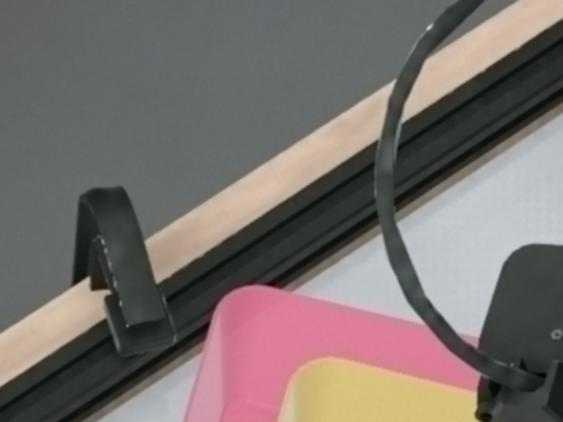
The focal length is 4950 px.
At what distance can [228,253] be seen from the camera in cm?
171.1

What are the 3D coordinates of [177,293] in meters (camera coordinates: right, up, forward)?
(-0.036, -0.028, 1.704)

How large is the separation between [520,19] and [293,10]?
936 millimetres

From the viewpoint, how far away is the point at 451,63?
5.872ft

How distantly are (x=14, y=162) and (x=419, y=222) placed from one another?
36.95 inches

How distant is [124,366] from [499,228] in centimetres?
15.3

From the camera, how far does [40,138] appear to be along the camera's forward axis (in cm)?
267.6

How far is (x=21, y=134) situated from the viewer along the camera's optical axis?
267.6cm

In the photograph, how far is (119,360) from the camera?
5.528 ft

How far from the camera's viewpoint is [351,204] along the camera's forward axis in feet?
5.66

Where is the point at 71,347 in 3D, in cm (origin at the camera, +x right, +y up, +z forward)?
(-7.1, -4.7, 168.6)

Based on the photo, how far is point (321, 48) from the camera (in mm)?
2722

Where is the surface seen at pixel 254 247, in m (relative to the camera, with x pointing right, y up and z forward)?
(-0.009, -0.013, 1.719)

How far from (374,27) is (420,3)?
0.03 m

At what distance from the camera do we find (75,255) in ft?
5.70

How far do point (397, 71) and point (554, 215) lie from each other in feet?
3.17

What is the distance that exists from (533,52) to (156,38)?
964 mm

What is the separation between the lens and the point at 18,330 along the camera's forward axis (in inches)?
67.53
